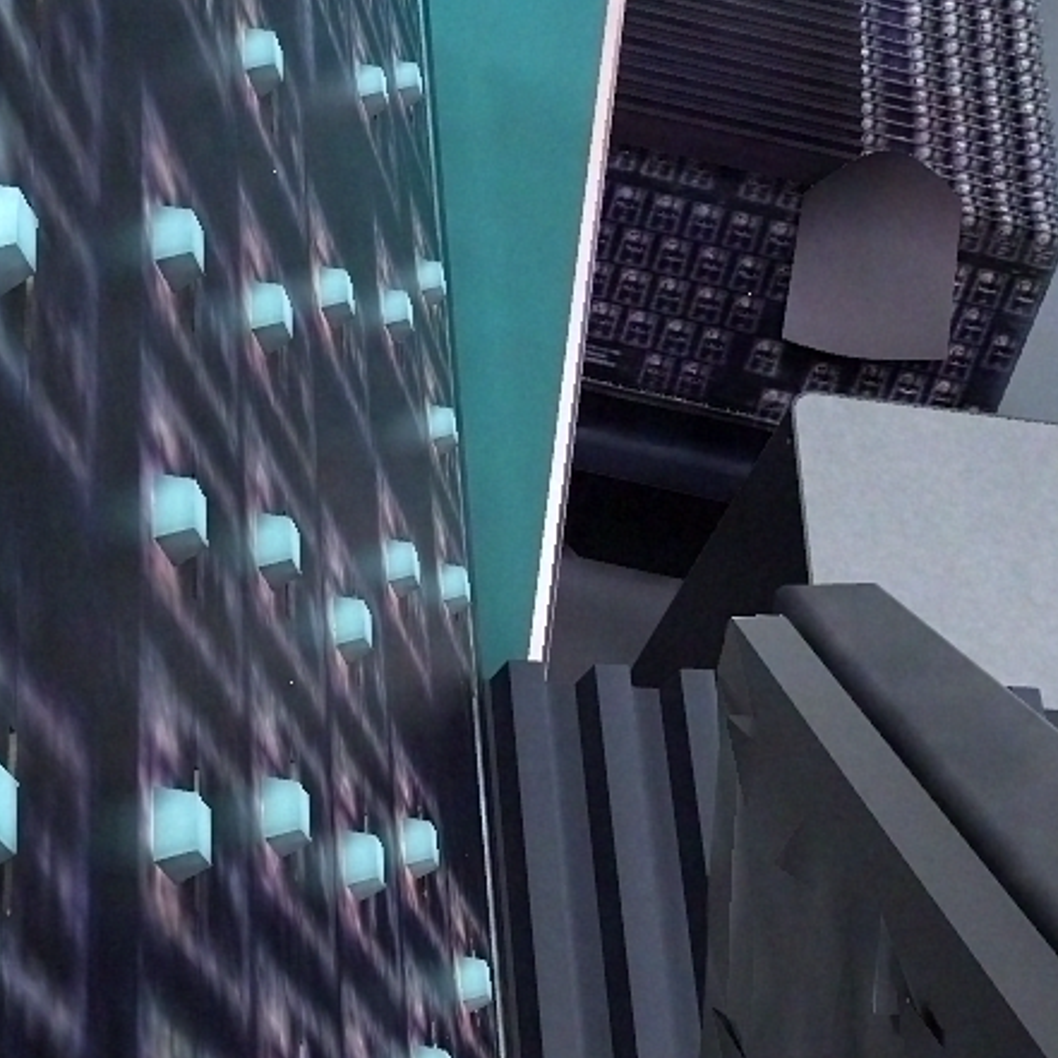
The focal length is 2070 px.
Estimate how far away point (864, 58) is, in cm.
101.8
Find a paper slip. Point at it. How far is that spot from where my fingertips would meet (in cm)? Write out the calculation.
Where the fingertips would meet: pixel (286, 914), depth ≈ 8.1 cm
Paper slip: pixel (881, 217), depth ≈ 96.2 cm
Ahead = object depth - fingertip depth = 96.2 - 8.1 = 88.1 cm
Right of the fingertips ≈ 24.7 cm
Down from the fingertips ≈ -25.9 cm
Straight-line distance = √(ahead² + right² + down²) = √(88.1² + 24.7² + (-25.9)²) = 95.1 cm
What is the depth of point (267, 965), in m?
0.12
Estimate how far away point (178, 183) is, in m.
0.13
